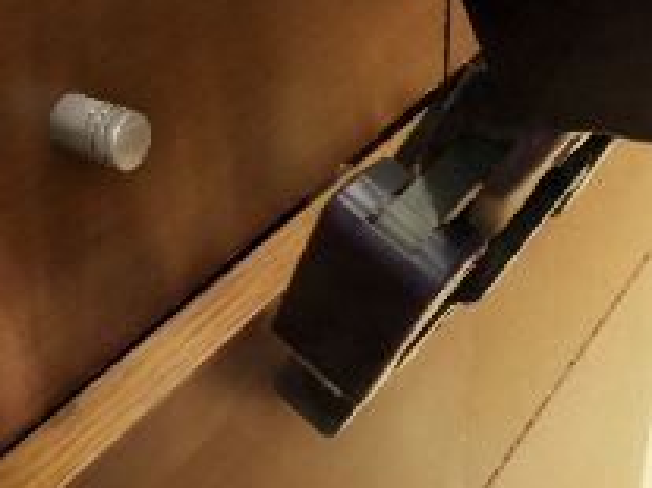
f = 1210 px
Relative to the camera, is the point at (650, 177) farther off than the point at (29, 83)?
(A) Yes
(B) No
(A) Yes
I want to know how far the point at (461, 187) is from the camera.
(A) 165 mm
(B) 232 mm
(B) 232 mm
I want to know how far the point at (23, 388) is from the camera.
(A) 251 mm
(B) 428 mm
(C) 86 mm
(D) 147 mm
(A) 251 mm
